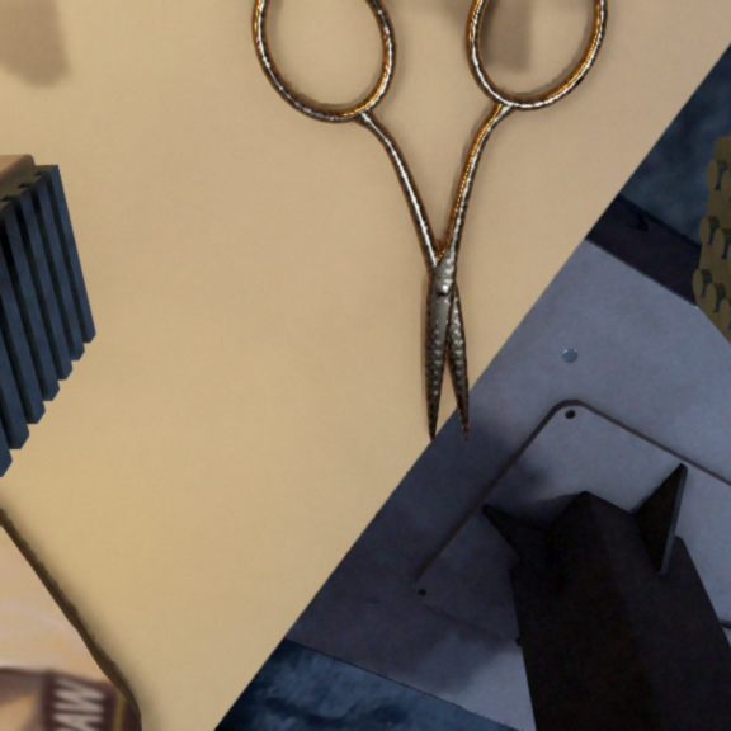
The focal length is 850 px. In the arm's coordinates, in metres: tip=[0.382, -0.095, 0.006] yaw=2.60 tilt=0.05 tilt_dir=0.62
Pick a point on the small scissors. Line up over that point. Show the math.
Small scissors: at (438, 320)
Where the gripper would land: (388, 101)
Error right in the image ≈ 0.007 m
Error up in the image ≈ -0.041 m
Image right, in the arm's axes = (cos(yaw), sin(yaw)) = (cos(2.60), sin(2.60)) = (-0.857, 0.516)
Image up, in the arm's axes = (-sin(yaw), cos(yaw)) = (-0.516, -0.857)
Move = error right × image right + error up × image up = 0.007 × (-0.857, 0.516) + (-0.041) × (-0.516, -0.857) = (0.015, 0.039) m
New position = tip + move = (0.382, -0.095) + (0.015, 0.039) = (0.397, -0.056) m
Distance to move = √(0.015² + 0.039²) = 0.042 m
Lined up before moving (within 0.02 m)? 0.042 ≥ 0.02, so no
